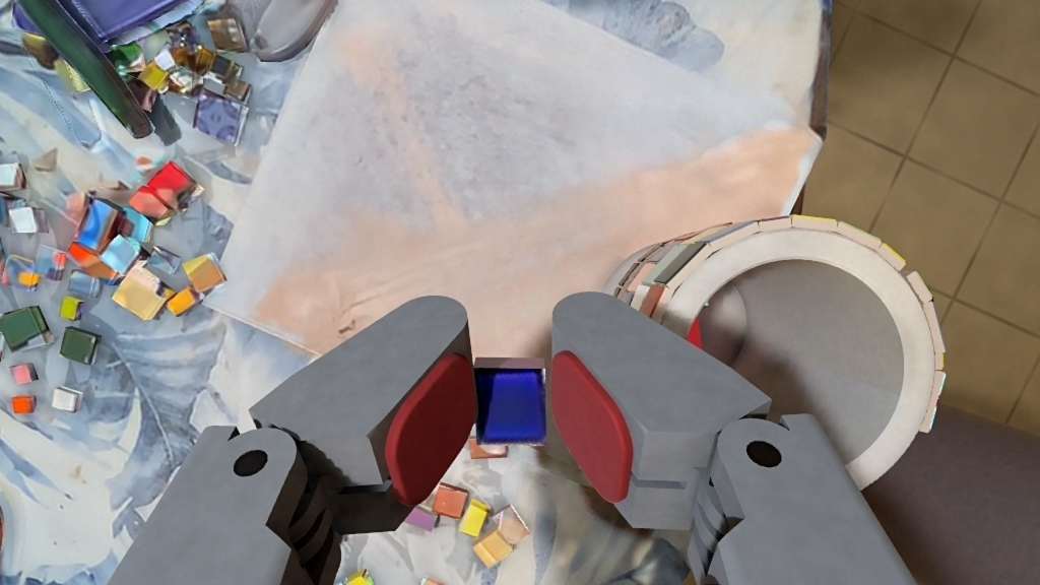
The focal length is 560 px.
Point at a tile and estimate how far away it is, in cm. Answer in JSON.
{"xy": [503, 399], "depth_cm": 15.4}
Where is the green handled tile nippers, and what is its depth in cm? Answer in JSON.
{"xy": [80, 47], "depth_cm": 29.0}
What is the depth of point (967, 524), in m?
0.390
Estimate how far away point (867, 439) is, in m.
0.196
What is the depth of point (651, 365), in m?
0.120
